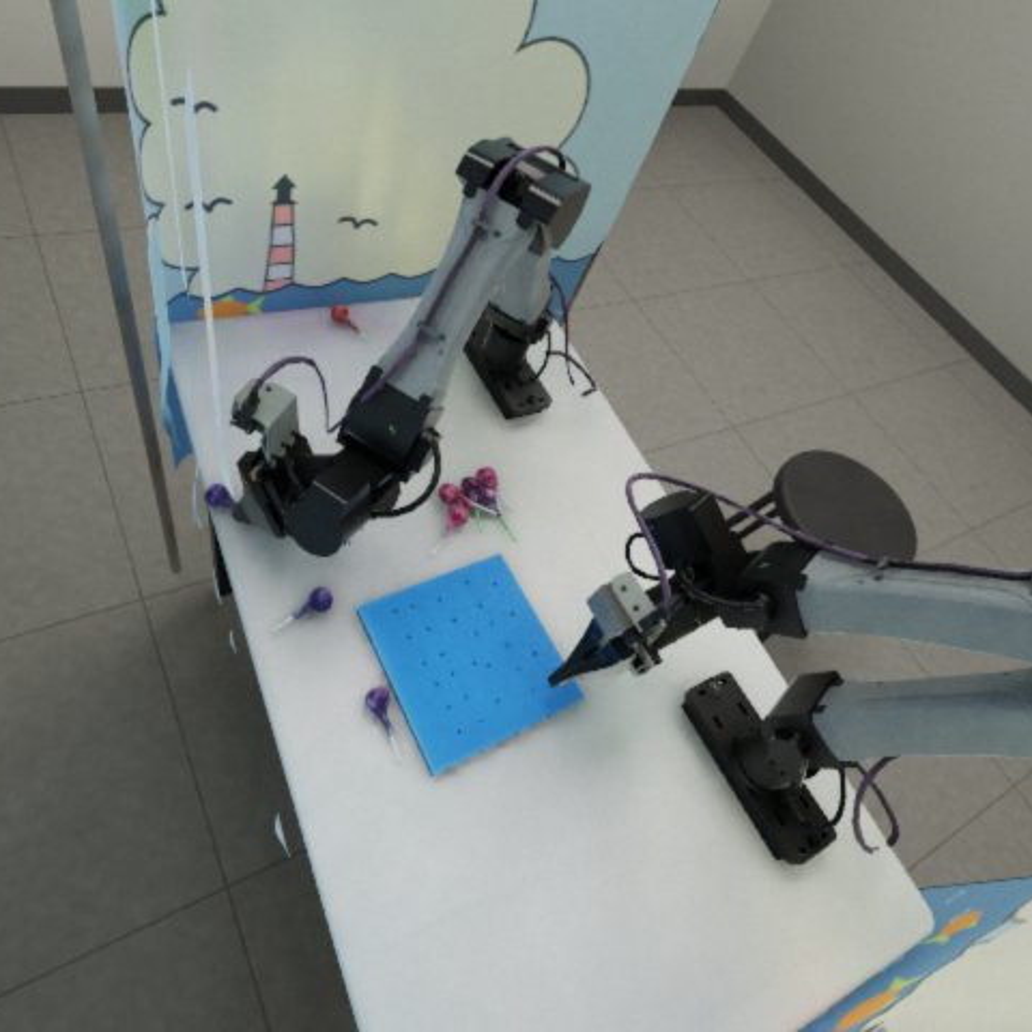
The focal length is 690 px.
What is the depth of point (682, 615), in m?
0.658
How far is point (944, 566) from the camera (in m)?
0.510
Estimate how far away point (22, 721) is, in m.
1.292
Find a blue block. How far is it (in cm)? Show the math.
Location: (467, 695)
Edge pixels: (430, 580), (508, 737)
Span in pixels = sqrt((508 - 430)^2 + (737 - 580)^2) = 175 px
Actual span ≈ 19.3 cm
Distance from the camera = focal length * actual span / span in pixels = 690 * 19.3 / 175 = 76.1 cm
